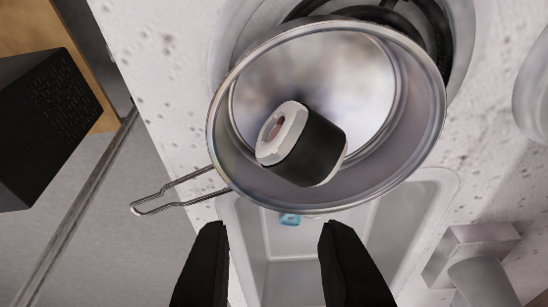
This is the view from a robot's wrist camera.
The gripper's remaining advance to be level with the silver metal pot at <314, 51> is 52mm.
Pixel <272, 67> is located 73mm from the end effector's fingertips.
To line up with the silver metal pot at <314, 51>, the gripper must shift right.
